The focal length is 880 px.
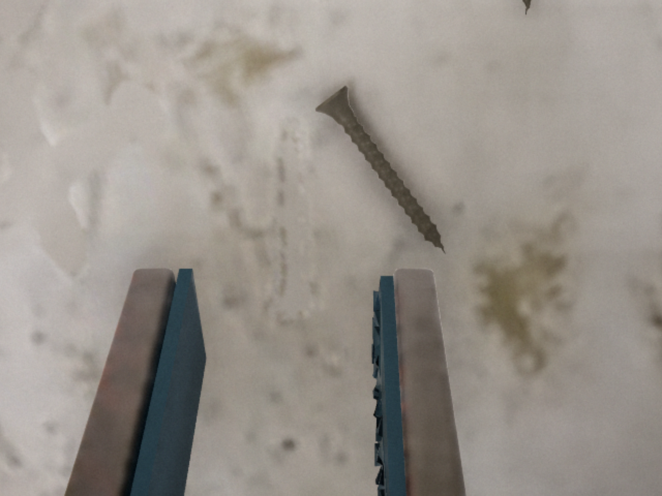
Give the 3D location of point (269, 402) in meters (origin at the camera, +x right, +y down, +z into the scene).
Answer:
(-0.013, 0.032, 0.184)

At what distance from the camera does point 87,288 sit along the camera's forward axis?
18.4cm

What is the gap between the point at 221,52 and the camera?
17.5 centimetres

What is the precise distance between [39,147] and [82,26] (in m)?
0.03

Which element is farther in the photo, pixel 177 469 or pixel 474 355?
pixel 474 355

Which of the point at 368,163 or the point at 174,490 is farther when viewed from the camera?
the point at 368,163

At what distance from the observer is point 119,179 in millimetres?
181

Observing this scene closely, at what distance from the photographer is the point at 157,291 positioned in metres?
0.13

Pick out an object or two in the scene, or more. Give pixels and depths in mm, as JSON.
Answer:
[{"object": "screw", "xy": [338, 105], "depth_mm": 168}]

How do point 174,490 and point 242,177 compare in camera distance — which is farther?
point 242,177

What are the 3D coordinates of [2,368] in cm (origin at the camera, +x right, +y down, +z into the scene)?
(-7.0, 2.6, 18.9)

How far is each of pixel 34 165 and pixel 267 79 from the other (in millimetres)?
51

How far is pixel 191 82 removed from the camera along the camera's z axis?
17.6 cm

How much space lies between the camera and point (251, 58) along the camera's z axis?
175 millimetres

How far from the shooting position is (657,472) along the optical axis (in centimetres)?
17.8

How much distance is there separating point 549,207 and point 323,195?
1.77 inches

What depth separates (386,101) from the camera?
0.17 meters

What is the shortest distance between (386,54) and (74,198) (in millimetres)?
70
